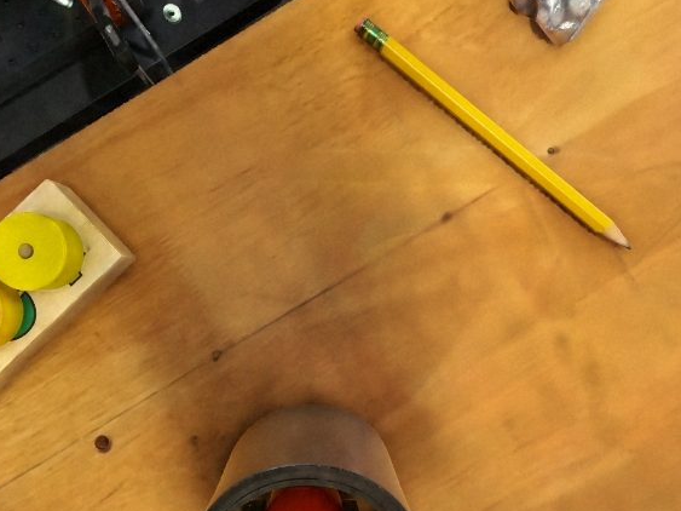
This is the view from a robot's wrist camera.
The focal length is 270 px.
If you measured straight from the yellow ring at x=50, y=233 to the yellow pencil at x=387, y=50 with a ruler, what would you get? Give it in centimeters. Answer: 18.5 cm
What's the camera's distance to the yellow pencil at x=387, y=50? Give it in centimeters. Answer: 15.6 cm
depth from camera for the yellow ring at x=50, y=233
Give it in centimeters. Answer: 11.1 cm
What's the distance to the spot at x=495, y=322 from the camera position? Give it in centimeters. Answer: 15.2 cm
Could you figure out which of the spot at x=165, y=42 and the spot at x=139, y=460 is farther away? Answer: The spot at x=165, y=42
What depth would a depth sensor at the camera report for the spot at x=316, y=87? Give it in centimeters. Answer: 15.7 cm
The spot at x=236, y=236 is how far from the camera? Give it in centimeters. Answer: 14.3 cm
